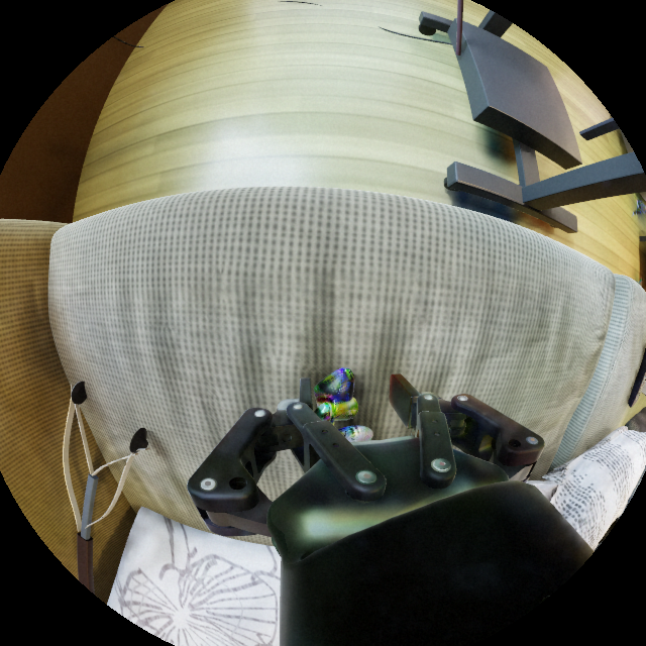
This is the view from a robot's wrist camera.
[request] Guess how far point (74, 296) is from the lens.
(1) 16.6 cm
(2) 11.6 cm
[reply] (1)
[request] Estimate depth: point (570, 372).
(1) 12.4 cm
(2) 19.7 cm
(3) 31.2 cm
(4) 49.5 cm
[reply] (2)
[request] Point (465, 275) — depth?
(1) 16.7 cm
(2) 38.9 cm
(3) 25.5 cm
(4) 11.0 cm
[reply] (1)
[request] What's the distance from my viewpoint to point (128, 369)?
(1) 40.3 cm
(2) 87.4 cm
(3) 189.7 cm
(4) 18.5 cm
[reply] (4)
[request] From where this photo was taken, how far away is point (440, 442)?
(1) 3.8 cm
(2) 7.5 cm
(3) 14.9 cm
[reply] (2)
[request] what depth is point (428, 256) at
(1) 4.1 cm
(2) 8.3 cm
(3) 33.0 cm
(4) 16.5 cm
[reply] (4)
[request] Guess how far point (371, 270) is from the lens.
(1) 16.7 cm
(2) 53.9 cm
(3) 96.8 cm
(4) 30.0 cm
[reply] (1)
